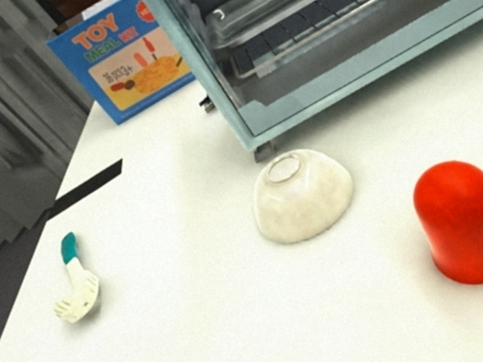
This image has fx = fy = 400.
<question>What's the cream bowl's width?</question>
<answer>Probably around 7.7 cm.</answer>
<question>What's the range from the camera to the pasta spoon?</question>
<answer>Around 36.5 cm.</answer>
